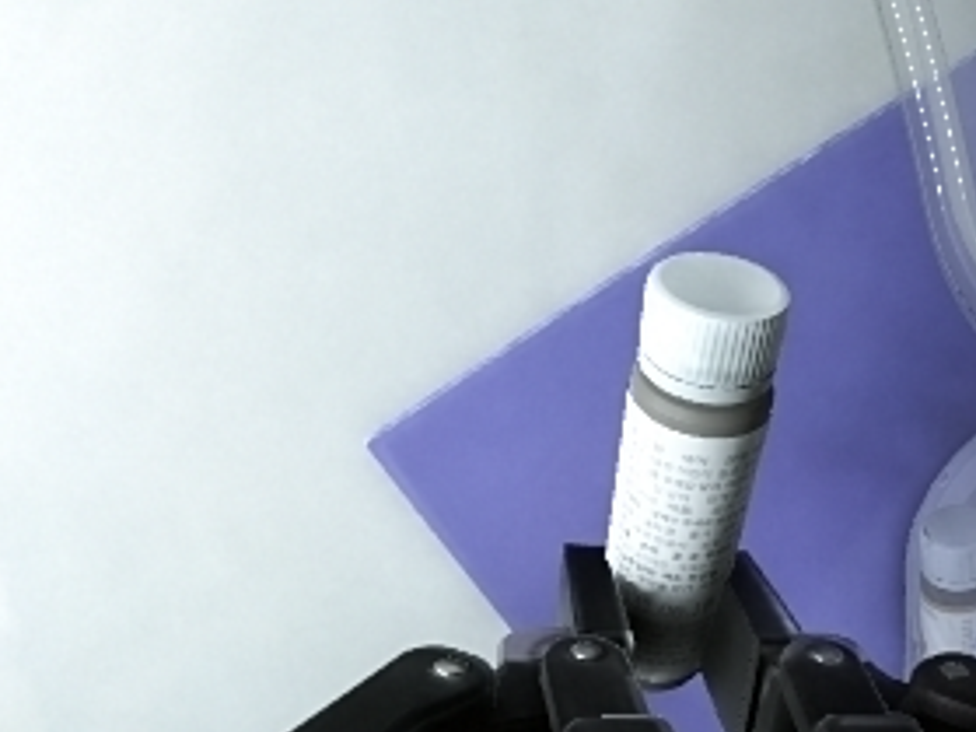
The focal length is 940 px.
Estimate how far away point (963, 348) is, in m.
0.21
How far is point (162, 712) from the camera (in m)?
0.24
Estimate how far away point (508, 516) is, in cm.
21.7
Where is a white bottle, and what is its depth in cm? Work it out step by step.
Pixel: (666, 558)
Edges: (612, 518), (738, 545)
Span in the image = √((738 − 612)² + (545 − 518)²) = 129 px
Physical span ≈ 2.1 cm
Depth = focal length × physical span ÷ span in the image = 940 × 2.1 ÷ 129 = 15.3 cm
